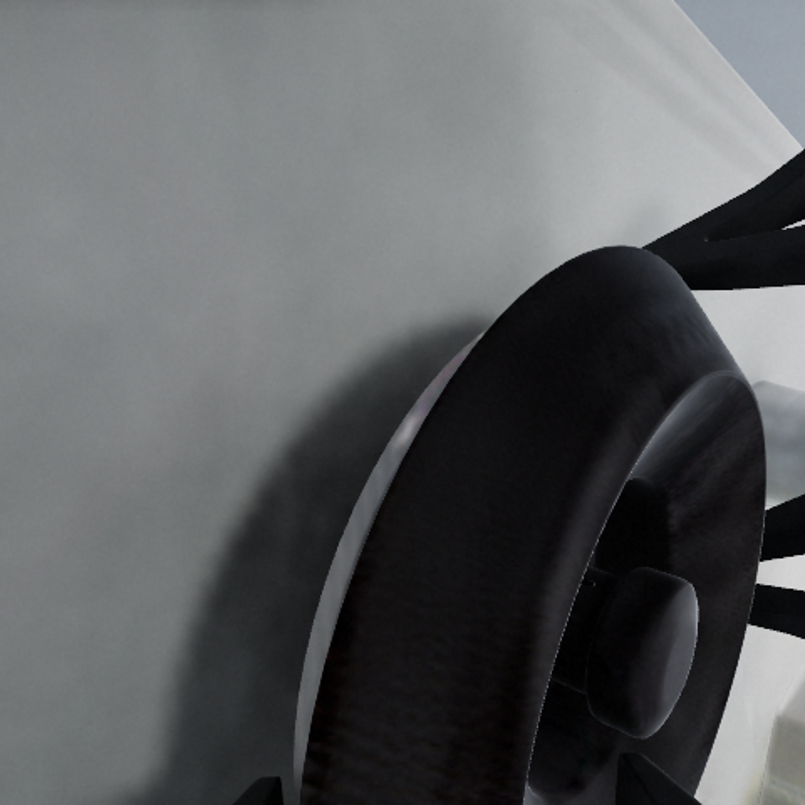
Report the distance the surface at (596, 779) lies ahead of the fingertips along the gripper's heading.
1.4 inches from the fingertips.
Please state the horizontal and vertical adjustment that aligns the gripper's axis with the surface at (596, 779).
Move the gripper 1.1 inches right and 1.1 inches down.
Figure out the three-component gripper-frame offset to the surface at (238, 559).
1.3 inches left, 1.0 inches up and 1.0 inches forward.
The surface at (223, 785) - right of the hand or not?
no
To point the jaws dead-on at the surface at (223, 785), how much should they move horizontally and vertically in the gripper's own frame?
In the gripper frame, pointing the fingers straight at the surface at (223, 785) calls for a shift of 1.4 inches left and 0.5 inches down.
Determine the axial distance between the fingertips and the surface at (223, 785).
0.8 inches ahead.
